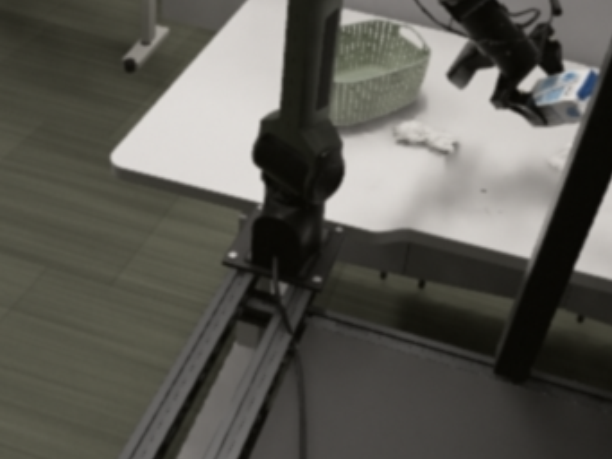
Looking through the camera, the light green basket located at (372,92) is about 117 centimetres away.
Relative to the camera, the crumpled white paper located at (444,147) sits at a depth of 117 centimetres.
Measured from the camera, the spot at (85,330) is 185 centimetres away.
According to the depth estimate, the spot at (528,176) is 115 centimetres from the camera.
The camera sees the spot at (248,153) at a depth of 115 centimetres.
